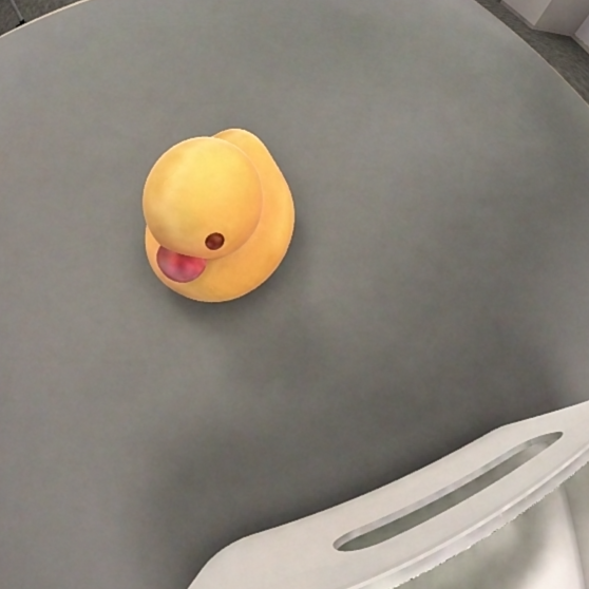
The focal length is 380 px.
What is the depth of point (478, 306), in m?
0.18
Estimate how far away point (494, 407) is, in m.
0.16
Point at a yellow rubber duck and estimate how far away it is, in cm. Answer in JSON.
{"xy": [211, 184], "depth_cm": 9.9}
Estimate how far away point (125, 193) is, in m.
0.16
